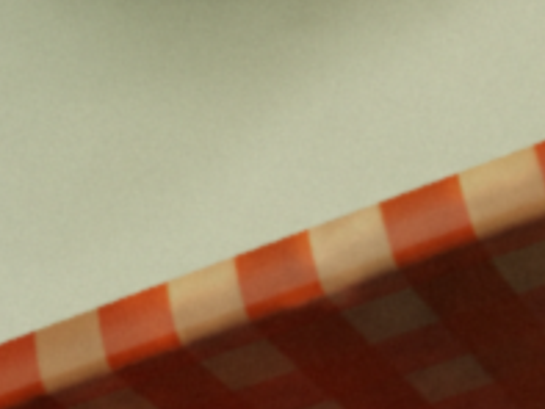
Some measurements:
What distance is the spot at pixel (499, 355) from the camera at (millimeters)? 110 mm
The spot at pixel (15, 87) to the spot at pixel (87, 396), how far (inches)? 5.6 in
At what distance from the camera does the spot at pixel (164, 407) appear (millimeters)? 111 mm
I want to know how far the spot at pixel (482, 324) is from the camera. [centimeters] 10.6 cm
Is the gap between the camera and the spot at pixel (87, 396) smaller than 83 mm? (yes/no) no
